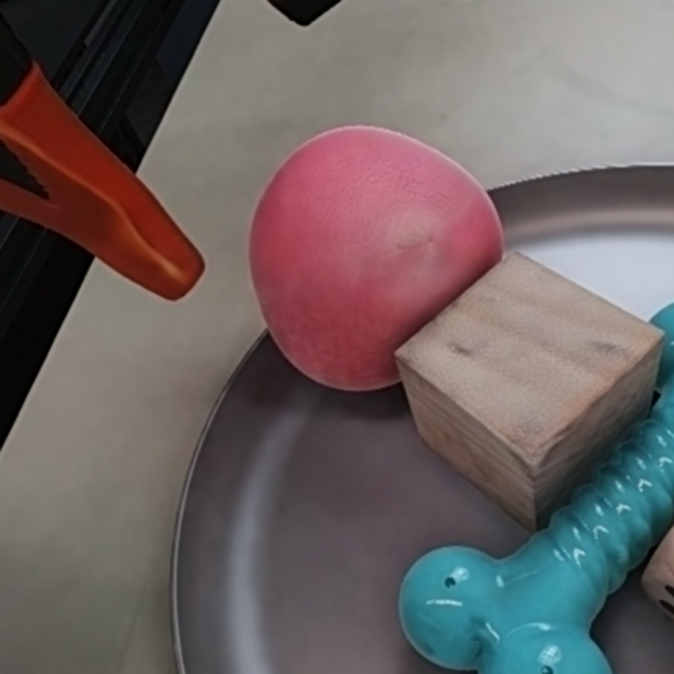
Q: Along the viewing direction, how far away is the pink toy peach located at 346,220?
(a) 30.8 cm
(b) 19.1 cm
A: b
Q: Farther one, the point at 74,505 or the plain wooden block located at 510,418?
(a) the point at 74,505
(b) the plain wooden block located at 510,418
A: a
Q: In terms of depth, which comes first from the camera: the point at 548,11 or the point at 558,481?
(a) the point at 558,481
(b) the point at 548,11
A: a
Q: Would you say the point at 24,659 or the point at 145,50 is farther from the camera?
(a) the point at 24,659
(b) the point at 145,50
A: b
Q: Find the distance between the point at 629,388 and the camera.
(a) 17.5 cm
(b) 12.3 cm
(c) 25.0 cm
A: a
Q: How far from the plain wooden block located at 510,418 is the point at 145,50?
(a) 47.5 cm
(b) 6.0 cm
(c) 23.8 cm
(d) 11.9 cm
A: a
